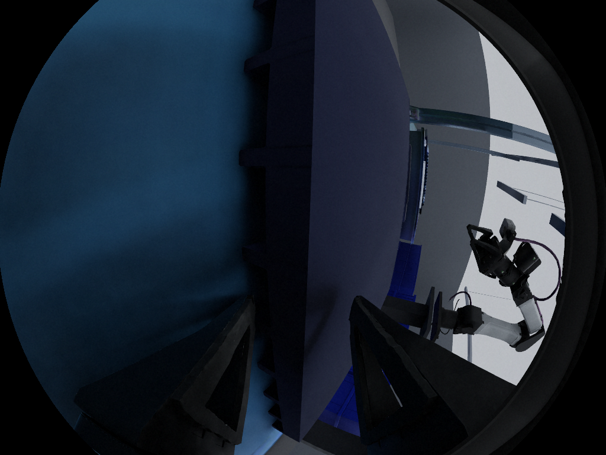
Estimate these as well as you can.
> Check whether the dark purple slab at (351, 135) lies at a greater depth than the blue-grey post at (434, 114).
no
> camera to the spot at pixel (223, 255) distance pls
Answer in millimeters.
Looks like 78 millimeters.
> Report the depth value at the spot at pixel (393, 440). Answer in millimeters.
About 36 millimeters from the camera.
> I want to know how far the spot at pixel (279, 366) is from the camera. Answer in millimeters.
I'd say 94 millimeters.
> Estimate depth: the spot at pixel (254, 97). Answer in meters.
Looks like 0.074 meters.
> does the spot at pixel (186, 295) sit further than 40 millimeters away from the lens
yes
